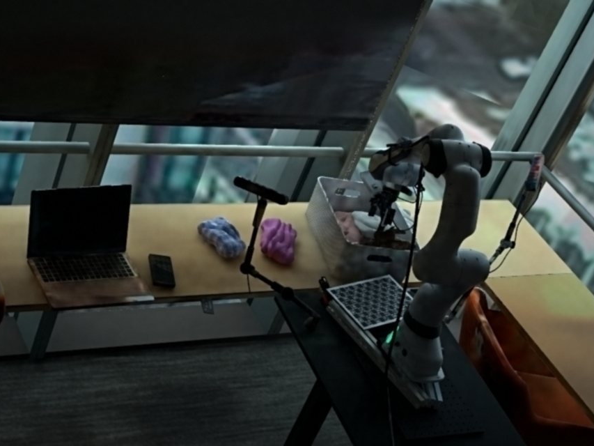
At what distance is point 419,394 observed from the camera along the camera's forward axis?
3715mm

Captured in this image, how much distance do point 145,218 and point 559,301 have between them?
158.8cm

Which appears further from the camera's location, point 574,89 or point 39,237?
point 574,89

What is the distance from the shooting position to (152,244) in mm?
3937

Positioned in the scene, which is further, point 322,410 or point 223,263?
point 322,410

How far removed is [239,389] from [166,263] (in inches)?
38.83

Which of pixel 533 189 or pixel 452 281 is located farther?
pixel 533 189

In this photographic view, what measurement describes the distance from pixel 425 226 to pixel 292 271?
0.749m

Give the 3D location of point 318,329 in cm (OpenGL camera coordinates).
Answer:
(6.8, -33.6, -387.5)

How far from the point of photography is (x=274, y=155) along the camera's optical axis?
4.341m

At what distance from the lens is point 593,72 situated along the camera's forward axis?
4.855 metres

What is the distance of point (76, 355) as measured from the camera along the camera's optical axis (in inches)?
177.61

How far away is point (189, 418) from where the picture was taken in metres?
4.460

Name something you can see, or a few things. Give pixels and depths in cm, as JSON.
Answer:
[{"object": "pink cloth", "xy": [282, 240], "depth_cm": 417.0}, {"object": "laptop", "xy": [64, 219], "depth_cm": 369.9}, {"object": "calibration board", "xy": [365, 306], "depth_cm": 395.9}, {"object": "black slab", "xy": [159, 275], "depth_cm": 379.8}, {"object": "blue checked cloth", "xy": [225, 237], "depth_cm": 402.9}]

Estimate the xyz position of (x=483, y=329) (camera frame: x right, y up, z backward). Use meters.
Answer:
(0.634, -0.363, -4.168)

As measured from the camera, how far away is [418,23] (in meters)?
4.207

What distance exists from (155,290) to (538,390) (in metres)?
1.629

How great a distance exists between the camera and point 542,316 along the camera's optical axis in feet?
14.525
